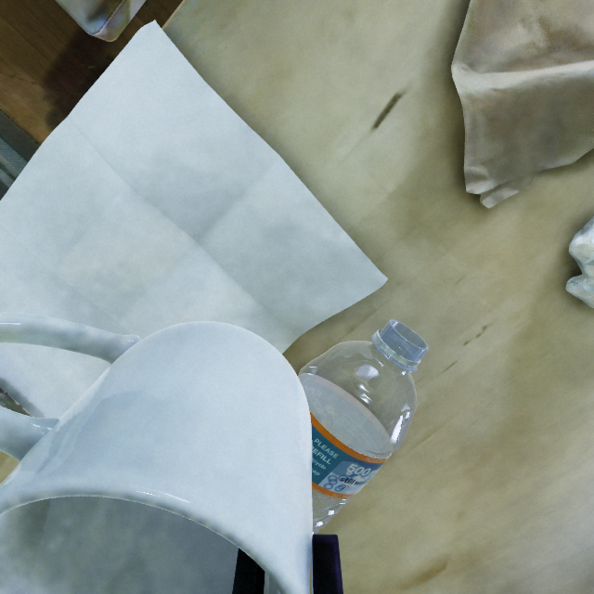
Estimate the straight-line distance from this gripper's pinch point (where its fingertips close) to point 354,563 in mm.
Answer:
265

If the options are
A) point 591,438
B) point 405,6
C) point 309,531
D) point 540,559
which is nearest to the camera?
point 309,531

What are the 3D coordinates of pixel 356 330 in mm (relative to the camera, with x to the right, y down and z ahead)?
(37, 21, 265)

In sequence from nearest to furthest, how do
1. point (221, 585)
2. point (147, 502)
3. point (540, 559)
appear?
point (147, 502) < point (221, 585) < point (540, 559)

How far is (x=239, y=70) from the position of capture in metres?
0.216

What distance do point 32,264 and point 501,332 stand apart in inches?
10.94

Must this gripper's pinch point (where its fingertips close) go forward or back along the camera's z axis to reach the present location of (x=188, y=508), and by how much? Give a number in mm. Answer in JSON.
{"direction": "back", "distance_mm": 34}

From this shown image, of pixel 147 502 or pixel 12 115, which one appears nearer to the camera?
pixel 147 502

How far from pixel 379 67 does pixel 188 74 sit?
0.092m

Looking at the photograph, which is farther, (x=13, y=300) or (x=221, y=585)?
(x=13, y=300)

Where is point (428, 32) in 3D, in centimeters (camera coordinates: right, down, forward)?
(6.3, -12.6, 20.7)

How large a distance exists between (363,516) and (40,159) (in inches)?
12.25

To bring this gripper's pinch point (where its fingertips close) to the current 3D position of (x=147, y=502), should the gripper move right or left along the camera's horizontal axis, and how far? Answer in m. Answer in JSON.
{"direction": "left", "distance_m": 0.027}

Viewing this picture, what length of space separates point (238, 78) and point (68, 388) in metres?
0.217

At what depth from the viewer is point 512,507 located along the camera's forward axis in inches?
12.26

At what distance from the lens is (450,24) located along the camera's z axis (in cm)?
20.6

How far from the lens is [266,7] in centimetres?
20.6

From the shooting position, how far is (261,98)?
0.220 metres

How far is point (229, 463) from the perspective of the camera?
0.097 m

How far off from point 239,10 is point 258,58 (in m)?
0.022

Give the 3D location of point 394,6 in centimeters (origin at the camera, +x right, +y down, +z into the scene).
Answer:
(4.6, -13.7, 20.4)

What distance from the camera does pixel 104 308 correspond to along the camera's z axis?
25.6 cm

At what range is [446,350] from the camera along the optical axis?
26.8cm

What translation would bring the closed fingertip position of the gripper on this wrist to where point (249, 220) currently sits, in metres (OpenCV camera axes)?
(-0.023, -0.110, 0.112)

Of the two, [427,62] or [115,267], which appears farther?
[115,267]

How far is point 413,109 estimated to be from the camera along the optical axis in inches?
8.64

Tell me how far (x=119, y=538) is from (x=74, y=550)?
17mm
